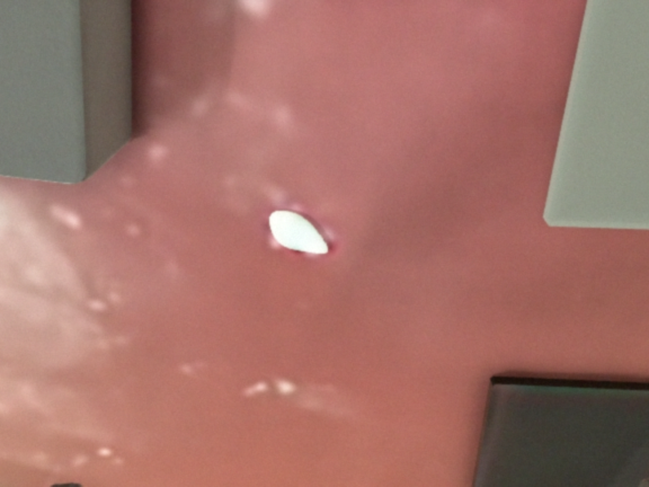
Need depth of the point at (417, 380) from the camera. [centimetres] About 14.9 cm.
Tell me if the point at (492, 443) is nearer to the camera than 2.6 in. No.
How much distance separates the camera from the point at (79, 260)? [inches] About 5.4 in.
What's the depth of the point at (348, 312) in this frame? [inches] About 5.5 in.
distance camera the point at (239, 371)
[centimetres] About 15.0 cm.
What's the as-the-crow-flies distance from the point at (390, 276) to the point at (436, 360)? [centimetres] About 2.7 cm.
